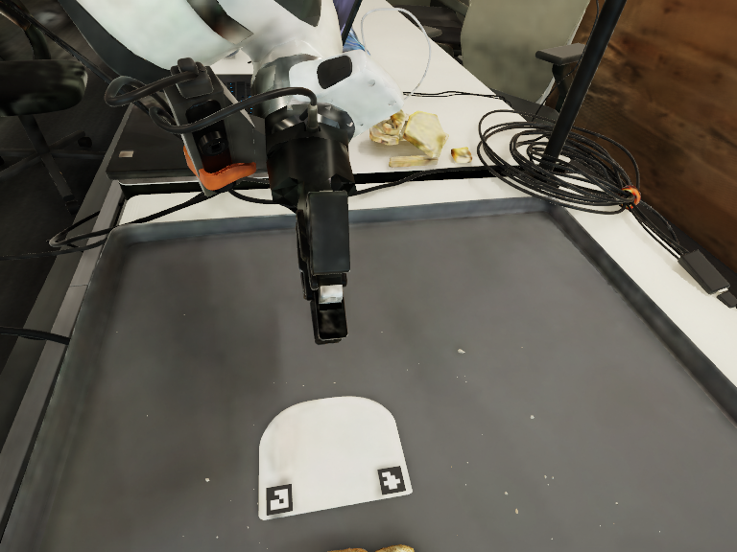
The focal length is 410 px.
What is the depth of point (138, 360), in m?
0.39
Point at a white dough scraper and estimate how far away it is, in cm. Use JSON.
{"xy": [294, 471], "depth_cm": 32.9}
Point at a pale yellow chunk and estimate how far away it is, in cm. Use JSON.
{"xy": [428, 139], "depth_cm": 69.4}
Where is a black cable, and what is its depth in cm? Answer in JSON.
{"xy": [61, 234], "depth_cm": 70.0}
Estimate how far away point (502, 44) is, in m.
1.55
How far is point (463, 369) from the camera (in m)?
0.41
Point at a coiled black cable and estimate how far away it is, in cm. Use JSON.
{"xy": [625, 194], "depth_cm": 64.7}
